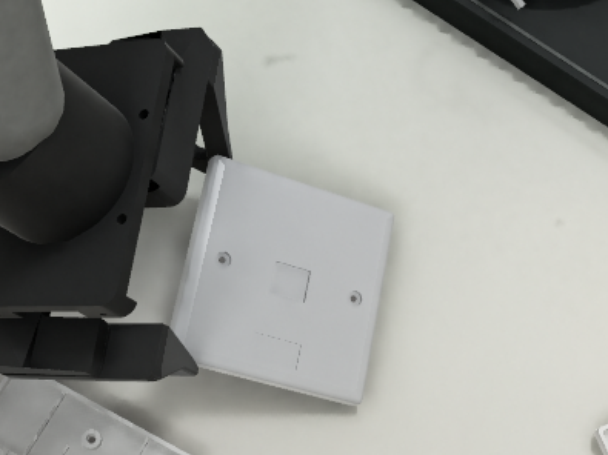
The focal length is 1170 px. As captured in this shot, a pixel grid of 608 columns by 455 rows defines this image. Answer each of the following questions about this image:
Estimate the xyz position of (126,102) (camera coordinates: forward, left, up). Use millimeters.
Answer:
(420, 63, 45)

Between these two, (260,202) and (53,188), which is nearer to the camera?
(53,188)

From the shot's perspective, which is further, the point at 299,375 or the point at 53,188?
the point at 299,375

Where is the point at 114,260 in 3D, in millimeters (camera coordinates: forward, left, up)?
(396, 63, -11)

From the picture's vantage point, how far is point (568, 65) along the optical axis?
21.98 inches

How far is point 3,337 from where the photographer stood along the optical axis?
42.3 cm

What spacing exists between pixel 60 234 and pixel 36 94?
0.063 meters

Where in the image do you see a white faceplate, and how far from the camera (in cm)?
[300,295], 50.1 cm

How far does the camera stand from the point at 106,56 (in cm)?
43.3

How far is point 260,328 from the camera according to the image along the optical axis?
490 millimetres

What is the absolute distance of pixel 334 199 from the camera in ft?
1.692

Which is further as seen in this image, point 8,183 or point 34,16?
point 8,183

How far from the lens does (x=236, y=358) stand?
0.483 m

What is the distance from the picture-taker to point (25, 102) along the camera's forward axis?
35.5cm

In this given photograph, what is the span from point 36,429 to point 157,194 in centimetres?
13.3

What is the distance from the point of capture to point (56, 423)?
0.494m

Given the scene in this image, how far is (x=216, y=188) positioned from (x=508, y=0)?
183mm

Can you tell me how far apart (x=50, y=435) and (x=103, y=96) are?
15.3 cm
